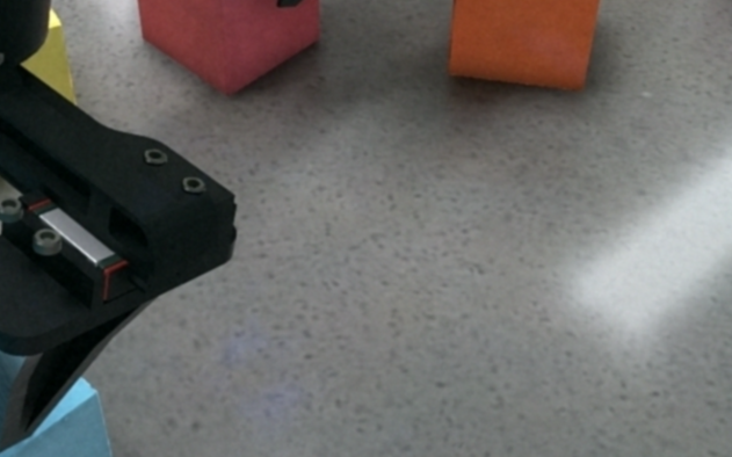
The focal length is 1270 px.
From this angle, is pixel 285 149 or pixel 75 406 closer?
pixel 75 406

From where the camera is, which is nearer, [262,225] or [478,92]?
[262,225]

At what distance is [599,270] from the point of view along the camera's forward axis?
1.522 feet

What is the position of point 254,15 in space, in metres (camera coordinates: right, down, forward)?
(-0.045, -0.086, 0.510)

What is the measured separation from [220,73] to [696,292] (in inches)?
8.12

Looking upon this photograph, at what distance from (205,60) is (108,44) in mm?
55

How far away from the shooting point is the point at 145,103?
1.715ft

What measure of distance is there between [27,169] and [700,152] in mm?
323

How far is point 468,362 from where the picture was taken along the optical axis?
1.424 feet

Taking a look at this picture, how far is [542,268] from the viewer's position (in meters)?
0.464

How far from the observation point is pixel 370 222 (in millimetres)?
479

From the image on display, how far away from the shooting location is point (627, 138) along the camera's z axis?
0.513m

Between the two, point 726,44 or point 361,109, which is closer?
point 361,109

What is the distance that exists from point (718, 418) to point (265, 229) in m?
0.173

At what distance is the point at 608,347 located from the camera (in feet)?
1.443

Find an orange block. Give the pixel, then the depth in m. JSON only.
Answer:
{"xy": [521, 36], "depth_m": 0.517}

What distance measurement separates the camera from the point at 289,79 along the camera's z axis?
0.535m

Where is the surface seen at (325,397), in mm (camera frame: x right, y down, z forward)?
(-14, 56, 423)
